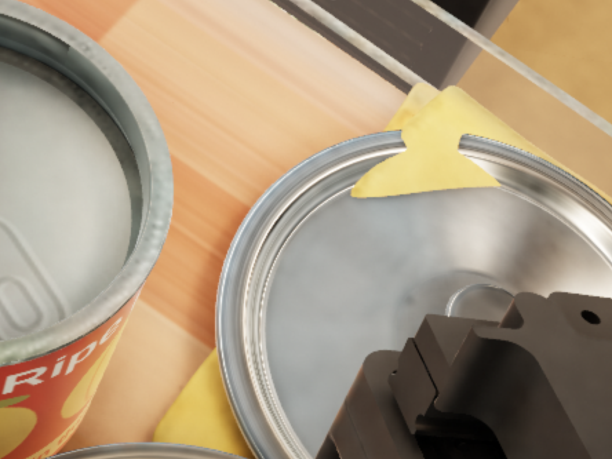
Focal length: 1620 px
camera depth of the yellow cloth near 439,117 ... 325 millimetres.
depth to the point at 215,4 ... 336 millimetres.
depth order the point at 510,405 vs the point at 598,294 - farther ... The point at 598,294.
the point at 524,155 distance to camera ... 327 millimetres.
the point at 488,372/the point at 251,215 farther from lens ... The point at 251,215.
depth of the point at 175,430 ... 280 millimetres.
